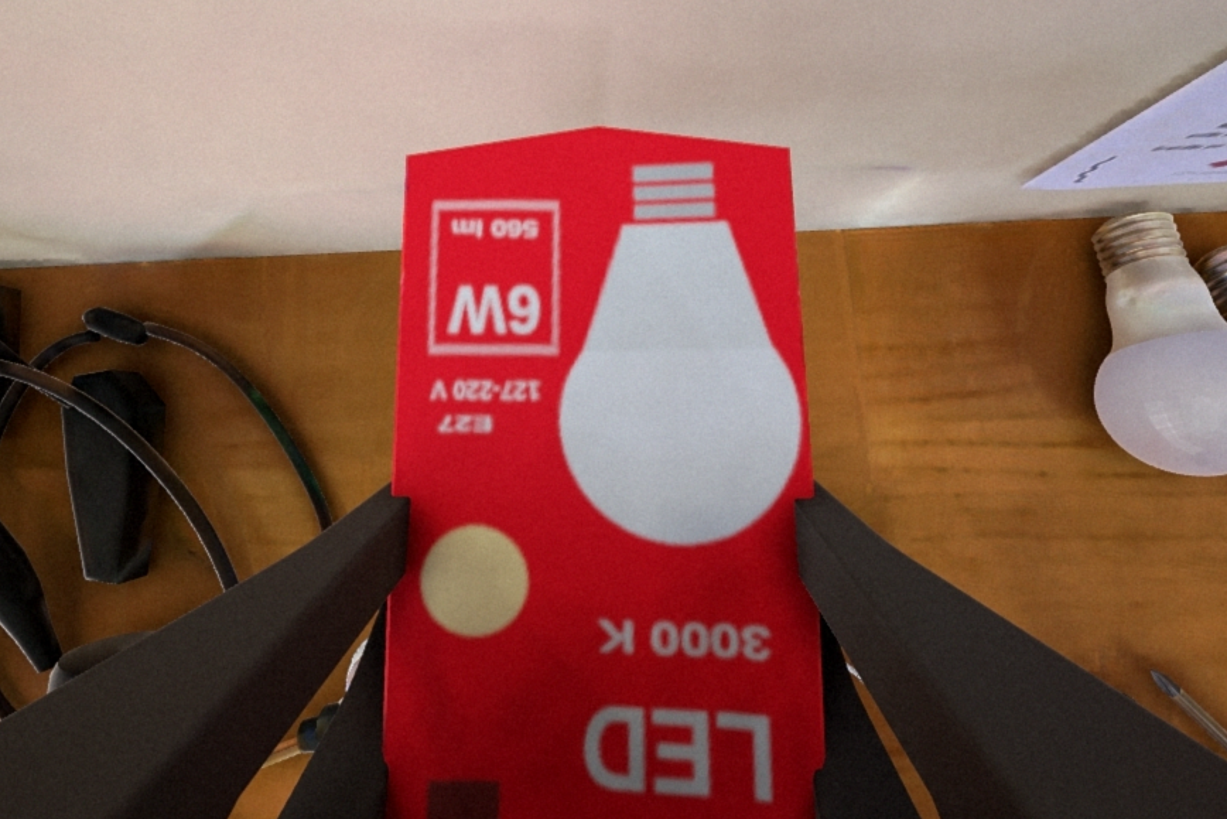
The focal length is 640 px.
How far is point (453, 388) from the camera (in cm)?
8.7
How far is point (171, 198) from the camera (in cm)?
19.2
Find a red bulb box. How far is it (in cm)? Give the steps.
Pixel: (649, 398)
Edge pixels: (411, 500), (794, 500)
Span in pixels = 794 - 411 = 383 px
Real span ≈ 5.1 cm
Distance = focal length × real span / span in pixels = 640 × 5.1 / 383 = 8.5 cm
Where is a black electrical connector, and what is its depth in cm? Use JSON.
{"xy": [106, 426], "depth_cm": 20.9}
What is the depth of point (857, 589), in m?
0.064
